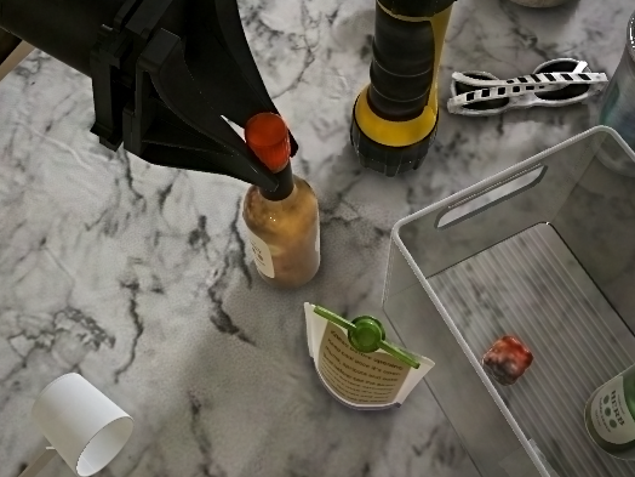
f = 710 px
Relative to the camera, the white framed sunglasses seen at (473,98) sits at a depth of 57.7 cm.
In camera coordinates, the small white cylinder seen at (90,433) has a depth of 43.9 cm.
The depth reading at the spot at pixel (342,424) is 48.8 cm.
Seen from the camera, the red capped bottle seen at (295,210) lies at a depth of 43.7 cm.
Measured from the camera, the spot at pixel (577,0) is 64.3 cm away.
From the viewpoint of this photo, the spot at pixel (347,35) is 63.0 cm away.
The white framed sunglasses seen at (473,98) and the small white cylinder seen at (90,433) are 38.2 cm apart.
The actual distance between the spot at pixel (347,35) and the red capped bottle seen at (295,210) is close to 25.5 cm.
